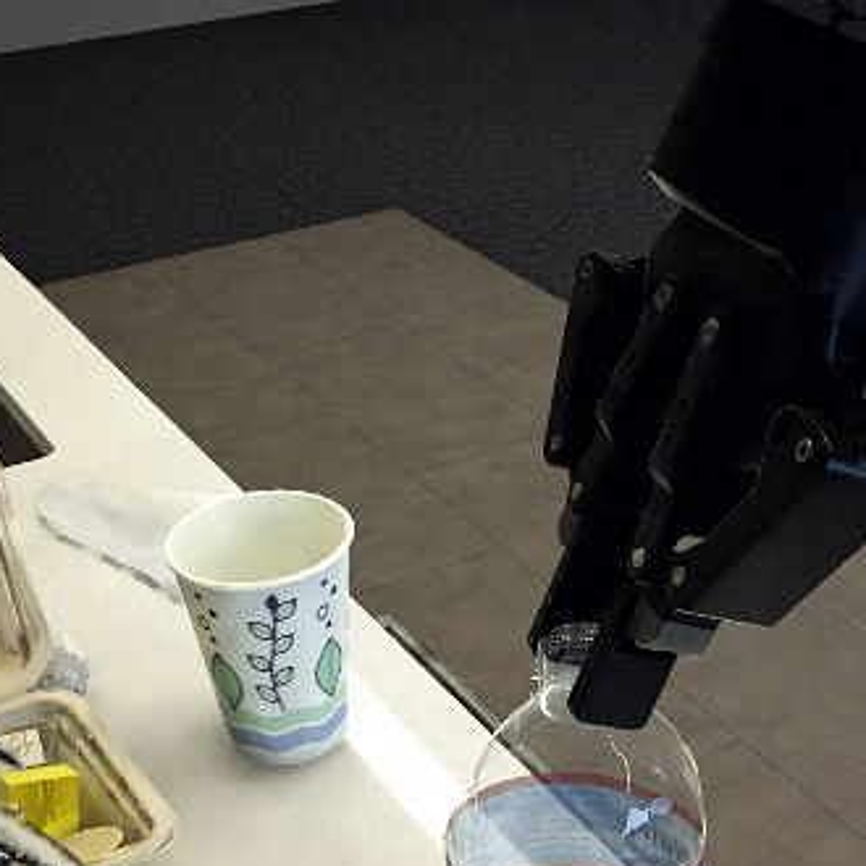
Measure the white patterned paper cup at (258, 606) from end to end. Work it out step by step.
Physical span ~ 13.3 cm
Endpoints: (258, 491), (258, 763)
Span in pixels = 763 - 491 = 272 px
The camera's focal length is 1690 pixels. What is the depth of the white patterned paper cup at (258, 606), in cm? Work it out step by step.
Depth = focal length * physical span / span in pixels = 1690 * 13.3 / 272 = 82.6 cm
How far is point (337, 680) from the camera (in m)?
0.814
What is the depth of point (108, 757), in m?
0.775
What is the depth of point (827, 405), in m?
0.367
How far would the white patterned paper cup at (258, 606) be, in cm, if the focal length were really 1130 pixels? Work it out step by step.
Depth = focal length * physical span / span in pixels = 1130 * 13.3 / 272 = 55.3 cm
